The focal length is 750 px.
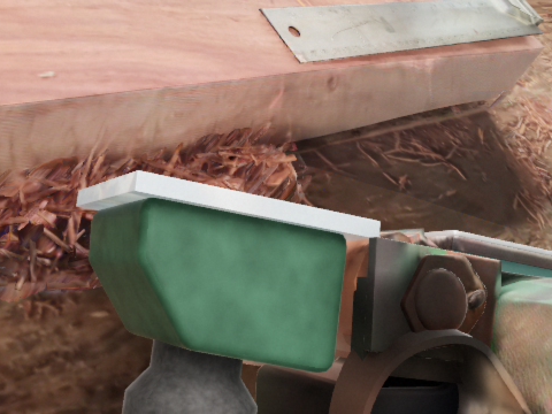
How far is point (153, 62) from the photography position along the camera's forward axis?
369 millimetres

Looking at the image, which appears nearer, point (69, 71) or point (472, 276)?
point (472, 276)

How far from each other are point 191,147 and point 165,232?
16.1 centimetres

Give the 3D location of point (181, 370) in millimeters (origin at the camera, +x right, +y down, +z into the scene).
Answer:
(-37, 64, 290)

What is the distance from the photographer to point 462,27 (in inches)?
23.72

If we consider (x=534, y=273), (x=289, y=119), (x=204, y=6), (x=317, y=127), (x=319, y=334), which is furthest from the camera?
(x=317, y=127)

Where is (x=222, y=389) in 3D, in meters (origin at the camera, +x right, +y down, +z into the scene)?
(-0.021, 0.070, 0.290)

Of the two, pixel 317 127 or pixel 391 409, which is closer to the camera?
pixel 391 409

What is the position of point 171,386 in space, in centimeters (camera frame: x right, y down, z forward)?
(-4.0, 6.9, 28.6)

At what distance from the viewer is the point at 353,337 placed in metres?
0.295

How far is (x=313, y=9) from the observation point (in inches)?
19.28

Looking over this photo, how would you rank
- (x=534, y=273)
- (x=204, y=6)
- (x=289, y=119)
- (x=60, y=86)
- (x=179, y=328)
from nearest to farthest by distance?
(x=179, y=328)
(x=60, y=86)
(x=534, y=273)
(x=204, y=6)
(x=289, y=119)

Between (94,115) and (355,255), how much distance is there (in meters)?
0.136

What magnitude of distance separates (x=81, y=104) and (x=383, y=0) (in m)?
0.315

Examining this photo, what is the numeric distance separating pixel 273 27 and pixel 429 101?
21.4 cm

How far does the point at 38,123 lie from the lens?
1.053 feet

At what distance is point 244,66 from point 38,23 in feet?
0.382

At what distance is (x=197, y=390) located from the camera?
0.285 metres

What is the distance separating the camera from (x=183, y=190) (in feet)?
0.870

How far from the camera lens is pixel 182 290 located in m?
0.268

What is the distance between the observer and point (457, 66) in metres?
0.603

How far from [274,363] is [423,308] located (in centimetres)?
6.1

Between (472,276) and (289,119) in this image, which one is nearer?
(472,276)
